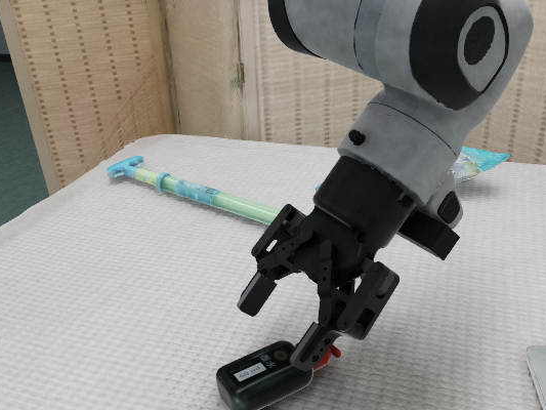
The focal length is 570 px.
Could you estimate how far the surface at [411, 313] is from the camera?
Answer: around 60.1 cm
Can you tell me whether the surface at [45, 217] or the surface at [152, 313] is closer to the camera?
Answer: the surface at [152, 313]
please estimate depth for the surface at [125, 283]
Answer: around 67.5 cm
Estimate the camera's range to the surface at [158, 69].
Answer: around 157.3 cm
How far off is the surface at [90, 349] from whoever took this picture?
Answer: around 56.9 cm
What's the camera's distance to the surface at [165, 25]?
Answer: around 150.0 cm
